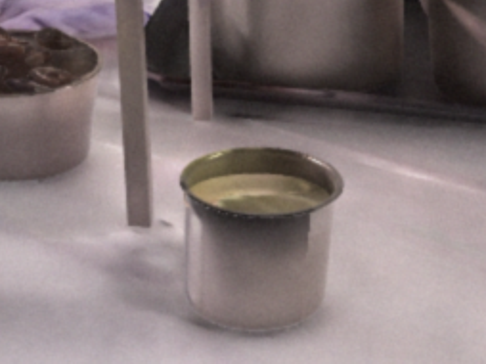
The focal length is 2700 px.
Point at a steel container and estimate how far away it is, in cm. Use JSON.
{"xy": [232, 288], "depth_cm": 206.8}
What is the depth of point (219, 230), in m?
2.055
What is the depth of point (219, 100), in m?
2.545
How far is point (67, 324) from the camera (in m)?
2.109
